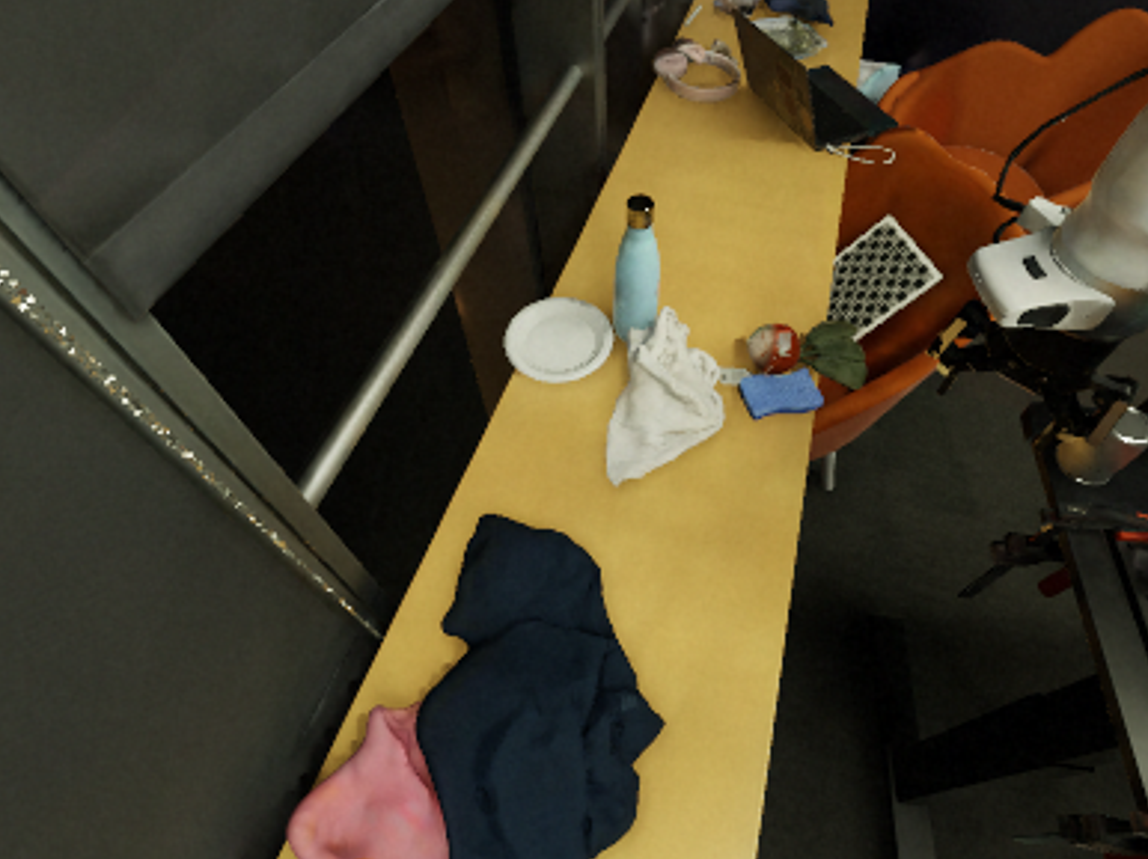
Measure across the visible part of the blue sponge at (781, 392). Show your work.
Physical size: about 11.7 cm
Endpoints: (740, 400), (817, 387)
Size in pixels = sqrt((817 - 740)^2 + (400 - 387)^2) = 78 px
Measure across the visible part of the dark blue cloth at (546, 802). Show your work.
Physical size: about 21.1 cm
Endpoints: (428, 770), (632, 825)
Size in pixels = sqrt((632 - 428)^2 + (825 - 770)^2) = 211 px
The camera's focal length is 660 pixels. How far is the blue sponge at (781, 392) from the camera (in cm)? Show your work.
Depth = focal length * physical size / size in pixels = 660 * 11.7 / 78 = 99.0 cm
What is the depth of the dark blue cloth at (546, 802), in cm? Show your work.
Depth = focal length * physical size / size in pixels = 660 * 21.1 / 211 = 66.0 cm
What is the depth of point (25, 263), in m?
0.355
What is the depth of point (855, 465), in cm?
174.8
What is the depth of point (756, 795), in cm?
68.5
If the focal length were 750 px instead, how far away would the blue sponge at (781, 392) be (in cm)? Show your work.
Depth = focal length * physical size / size in pixels = 750 * 11.7 / 78 = 112.5 cm
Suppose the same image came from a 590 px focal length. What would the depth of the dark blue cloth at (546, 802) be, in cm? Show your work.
Depth = focal length * physical size / size in pixels = 590 * 21.1 / 211 = 59.0 cm
